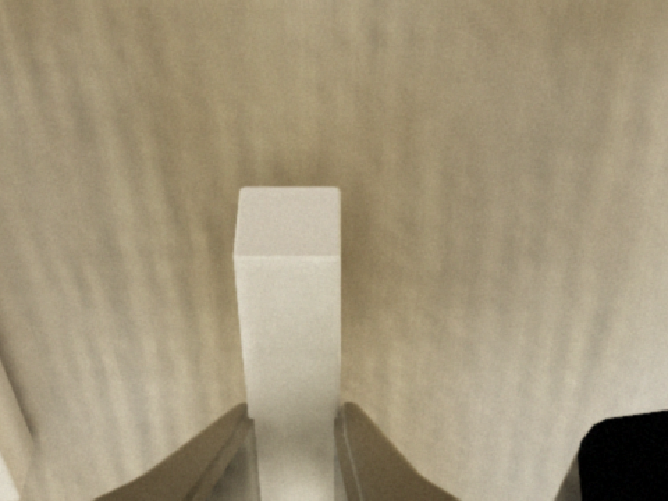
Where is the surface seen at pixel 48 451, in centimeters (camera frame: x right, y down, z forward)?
(-4.5, 3.2, 16.7)

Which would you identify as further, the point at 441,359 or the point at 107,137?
the point at 441,359

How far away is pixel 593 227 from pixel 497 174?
16 millimetres

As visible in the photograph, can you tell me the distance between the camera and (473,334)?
0.485 ft

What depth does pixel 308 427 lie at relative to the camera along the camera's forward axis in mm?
116

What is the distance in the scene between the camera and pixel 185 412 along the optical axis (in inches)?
6.30

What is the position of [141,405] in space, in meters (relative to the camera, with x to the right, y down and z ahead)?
(-0.029, 0.023, 0.159)

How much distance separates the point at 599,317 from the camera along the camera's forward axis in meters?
0.145

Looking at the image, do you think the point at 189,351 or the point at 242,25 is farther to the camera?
the point at 189,351

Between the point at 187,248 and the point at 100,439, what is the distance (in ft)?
0.147

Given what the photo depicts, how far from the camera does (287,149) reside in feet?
0.410

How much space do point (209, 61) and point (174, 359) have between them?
0.169 feet

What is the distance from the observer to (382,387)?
0.511 feet

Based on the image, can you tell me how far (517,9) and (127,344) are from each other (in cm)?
7.3

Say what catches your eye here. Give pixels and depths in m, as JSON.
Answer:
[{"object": "wooden rectangular block", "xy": [288, 408], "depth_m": 0.113}]

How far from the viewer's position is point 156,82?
118 mm

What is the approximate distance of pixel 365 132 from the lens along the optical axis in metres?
0.123
